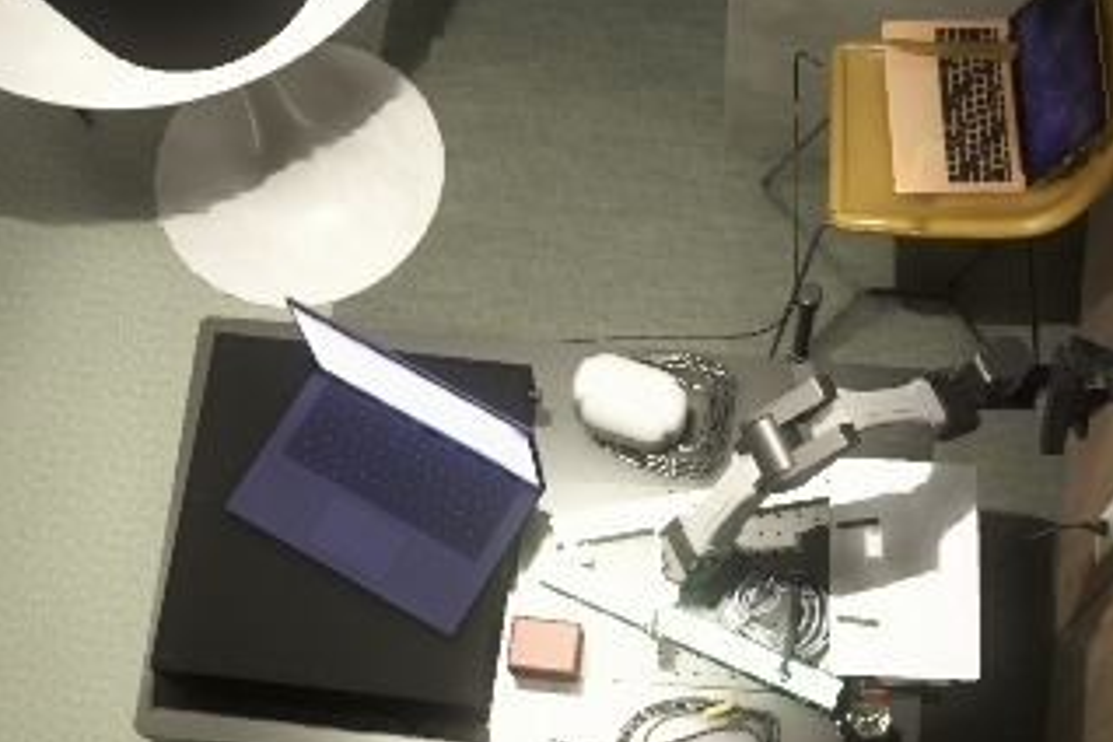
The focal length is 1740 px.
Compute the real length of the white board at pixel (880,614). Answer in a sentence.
That's around 0.30 m.
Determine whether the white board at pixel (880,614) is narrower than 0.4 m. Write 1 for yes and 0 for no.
1
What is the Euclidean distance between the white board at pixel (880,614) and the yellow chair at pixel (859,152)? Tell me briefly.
approx 0.87 m
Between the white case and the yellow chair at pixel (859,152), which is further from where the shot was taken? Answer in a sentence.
The yellow chair, it's more distant.
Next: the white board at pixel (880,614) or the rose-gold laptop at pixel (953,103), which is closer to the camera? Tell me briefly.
The white board.
